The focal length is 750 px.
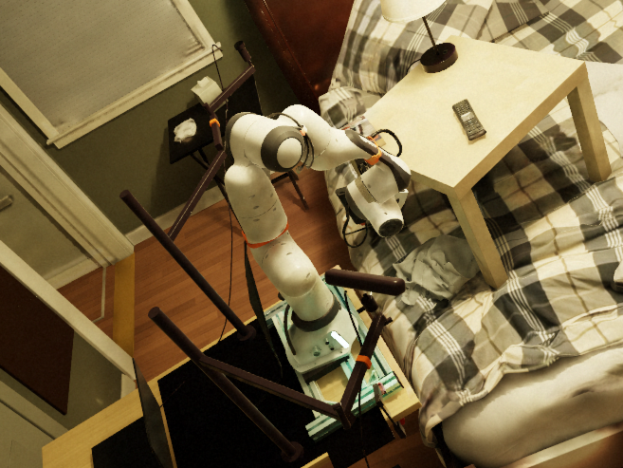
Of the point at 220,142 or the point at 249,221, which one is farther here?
the point at 220,142

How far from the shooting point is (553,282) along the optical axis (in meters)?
2.178

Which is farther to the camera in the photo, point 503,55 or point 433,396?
point 503,55

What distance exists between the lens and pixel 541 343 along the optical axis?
2.107 meters

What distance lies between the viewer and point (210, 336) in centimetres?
373.3

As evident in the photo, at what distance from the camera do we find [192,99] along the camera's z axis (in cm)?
404.8

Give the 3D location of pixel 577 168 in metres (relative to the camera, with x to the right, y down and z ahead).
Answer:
(0.870, -0.213, 2.491)

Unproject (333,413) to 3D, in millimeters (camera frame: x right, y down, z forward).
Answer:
(41, 337, 1400)

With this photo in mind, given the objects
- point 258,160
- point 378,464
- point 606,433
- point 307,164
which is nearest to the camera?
point 258,160

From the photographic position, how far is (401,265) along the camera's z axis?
2.449 metres

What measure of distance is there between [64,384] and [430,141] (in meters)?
1.915

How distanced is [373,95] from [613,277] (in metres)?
1.521

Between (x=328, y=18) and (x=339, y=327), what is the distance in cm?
189.1

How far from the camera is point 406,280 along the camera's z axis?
2451 millimetres

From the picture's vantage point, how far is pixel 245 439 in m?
2.077

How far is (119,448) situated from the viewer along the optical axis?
7.369ft

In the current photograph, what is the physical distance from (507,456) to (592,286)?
53.7 cm
